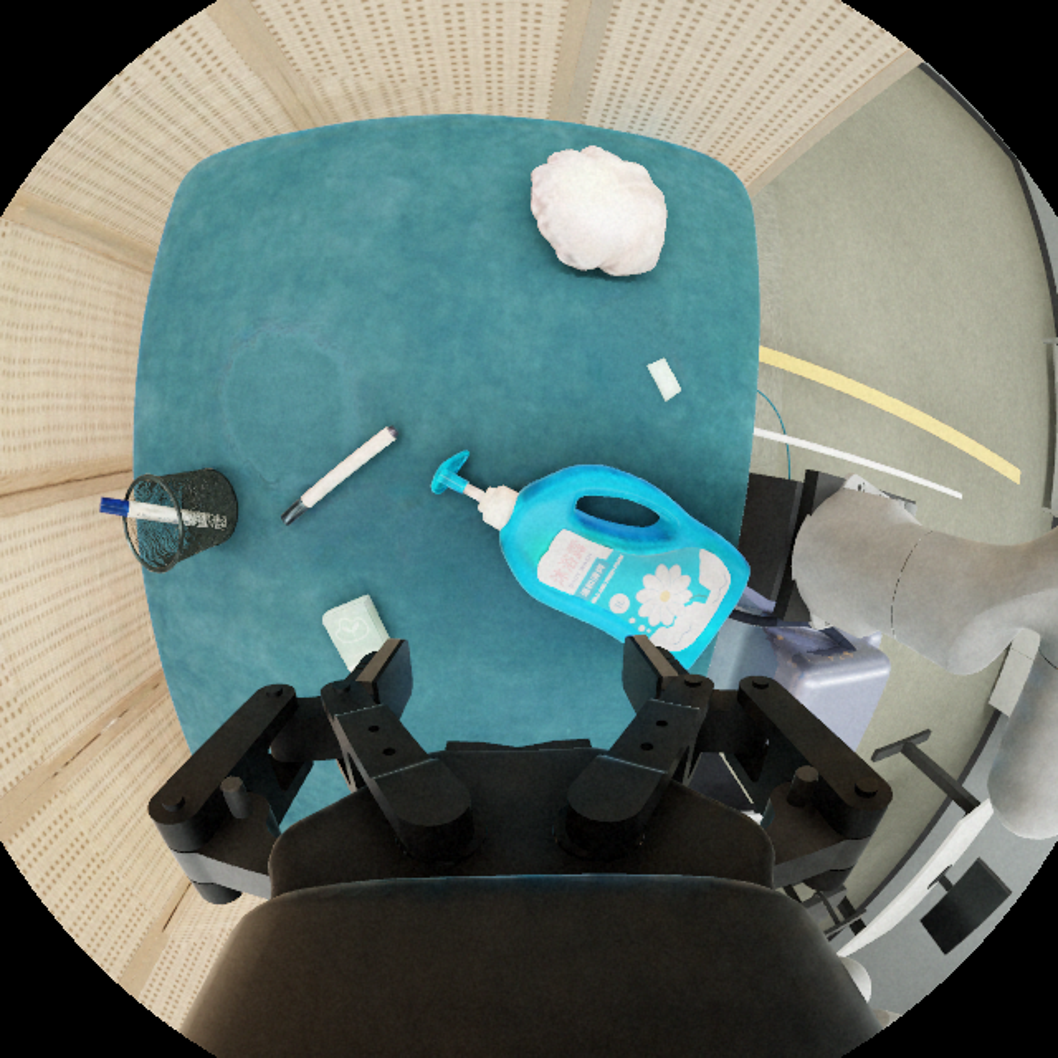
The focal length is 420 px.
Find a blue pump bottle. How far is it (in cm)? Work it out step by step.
Position in the image: (627, 579)
Edge pixels: (590, 623), (657, 488)
Apparent size = √((657 − 590)² + (623 − 488)²) = 151 px
True size ≈ 12.9 cm
Depth = focal length × true size ÷ apparent size = 420 × 12.9 ÷ 151 = 35.9 cm
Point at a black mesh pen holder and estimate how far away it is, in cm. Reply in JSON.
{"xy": [200, 491], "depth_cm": 31.2}
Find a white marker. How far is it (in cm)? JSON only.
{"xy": [343, 470], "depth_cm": 35.7}
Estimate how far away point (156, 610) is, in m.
0.388
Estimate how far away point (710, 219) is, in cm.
33.5
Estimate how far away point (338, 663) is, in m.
0.411
